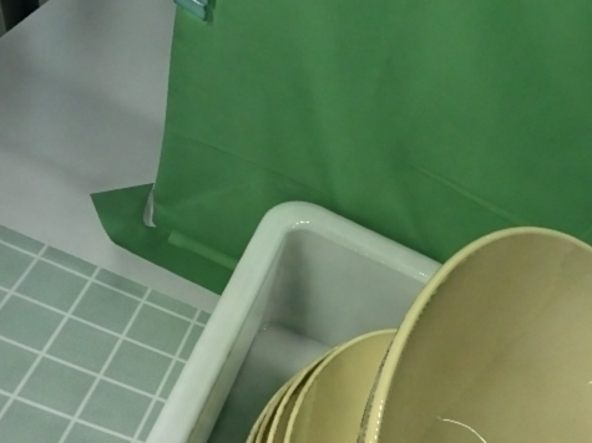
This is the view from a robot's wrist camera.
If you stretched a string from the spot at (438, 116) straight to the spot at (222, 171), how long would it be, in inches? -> around 7.3 inches
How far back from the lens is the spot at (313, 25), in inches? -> around 13.0 inches
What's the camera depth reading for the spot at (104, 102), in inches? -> around 24.1 inches
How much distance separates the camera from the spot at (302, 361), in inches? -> around 19.0 inches
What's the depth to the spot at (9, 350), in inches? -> around 17.0 inches
